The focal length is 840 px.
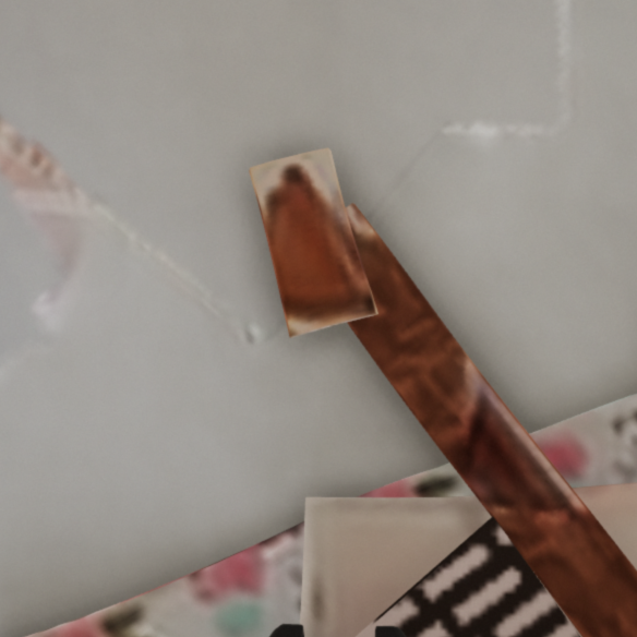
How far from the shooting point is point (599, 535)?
120mm

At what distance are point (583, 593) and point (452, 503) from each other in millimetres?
22

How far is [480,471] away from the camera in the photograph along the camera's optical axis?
0.122m

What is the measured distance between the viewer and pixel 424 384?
125 millimetres

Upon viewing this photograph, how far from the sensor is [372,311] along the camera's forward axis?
122 millimetres

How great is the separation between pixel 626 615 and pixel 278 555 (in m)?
0.051

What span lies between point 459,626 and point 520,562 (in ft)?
0.041

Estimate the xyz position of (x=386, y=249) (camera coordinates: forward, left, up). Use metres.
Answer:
(0.128, -0.010, 0.011)

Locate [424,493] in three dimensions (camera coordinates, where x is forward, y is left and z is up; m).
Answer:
(0.130, -0.017, -0.027)

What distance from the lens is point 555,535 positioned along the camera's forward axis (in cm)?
12.0

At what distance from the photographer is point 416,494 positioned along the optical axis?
0.130 metres

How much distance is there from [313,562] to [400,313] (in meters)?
0.039

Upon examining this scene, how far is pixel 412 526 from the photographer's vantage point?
12.5cm

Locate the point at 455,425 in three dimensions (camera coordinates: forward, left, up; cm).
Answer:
(12.3, -2.0, -1.6)

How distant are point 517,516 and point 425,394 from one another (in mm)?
22

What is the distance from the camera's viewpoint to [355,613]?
0.124m

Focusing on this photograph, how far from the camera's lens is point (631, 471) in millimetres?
127
